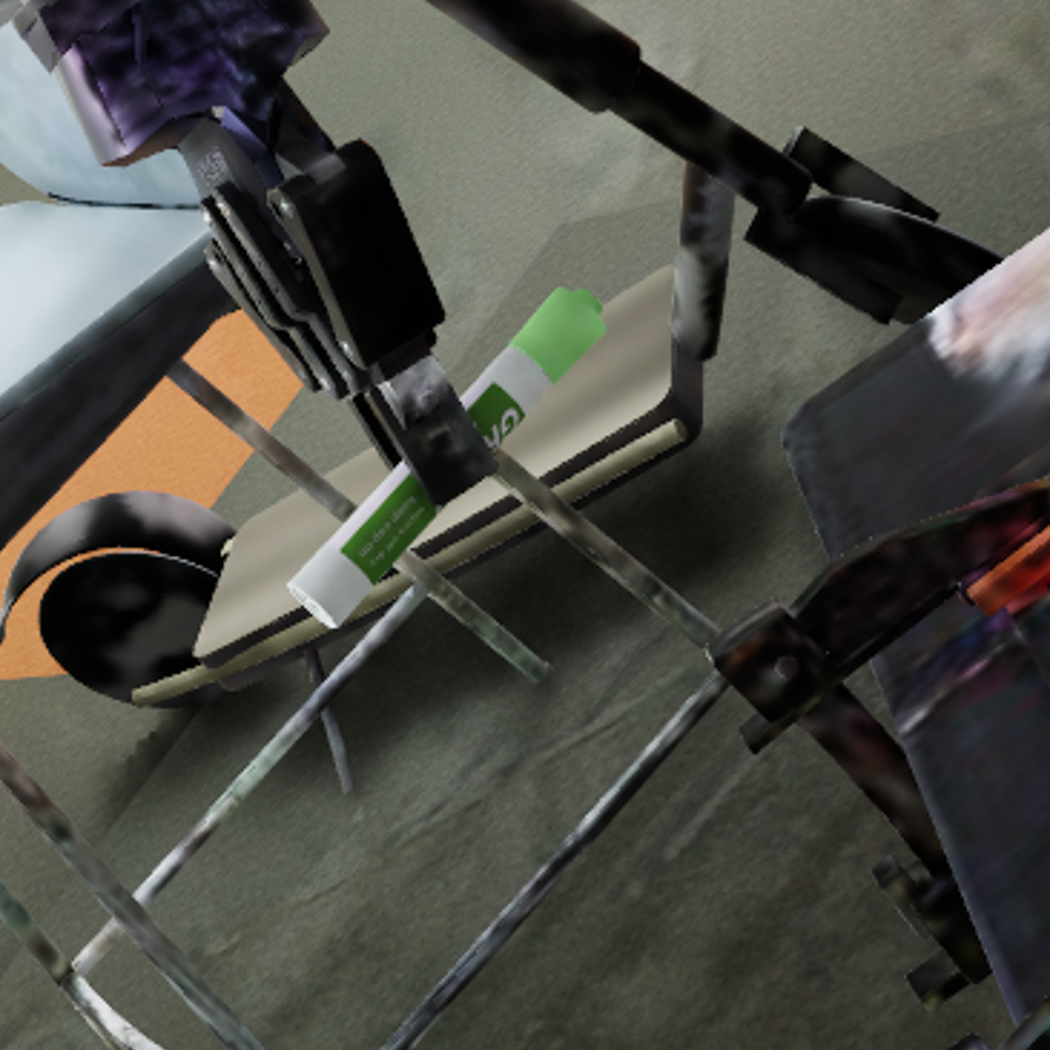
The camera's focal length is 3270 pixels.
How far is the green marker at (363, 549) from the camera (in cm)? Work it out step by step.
Physical size ≈ 4.7 cm
Endpoints: (308, 610), (421, 487)
Size in the image = √((421 - 308)² + (610 - 487)²) = 167 px
Distance = focal length · physical size / size in the image = 3270 · 4.7 / 167 = 92.0 cm
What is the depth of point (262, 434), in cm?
255.4
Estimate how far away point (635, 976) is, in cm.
230.2
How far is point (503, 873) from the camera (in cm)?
252.6
